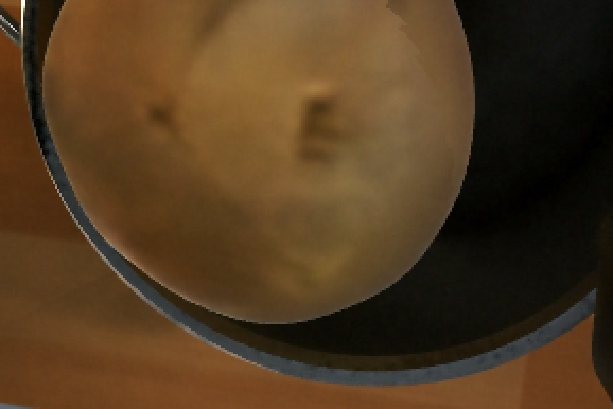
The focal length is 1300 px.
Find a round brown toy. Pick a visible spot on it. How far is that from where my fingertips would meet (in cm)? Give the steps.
Where the fingertips would meet: at (262, 233), depth: about 17.8 cm
Round brown toy: at (285, 41), depth: about 21.2 cm
Forward = object depth - fingertip depth = 21.2 - 17.8 = 3.4 cm
Right of the fingertips: about 0.4 cm
Down from the fingertips: about -2.8 cm
Straight-line distance = sqrt(forward^2 + right^2 + down^2) = sqrt(3.4^2 + 0.4^2 + (-2.8)^2) = 4.4 cm
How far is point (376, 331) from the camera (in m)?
0.270
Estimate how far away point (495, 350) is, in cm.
25.1
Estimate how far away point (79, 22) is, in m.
0.227
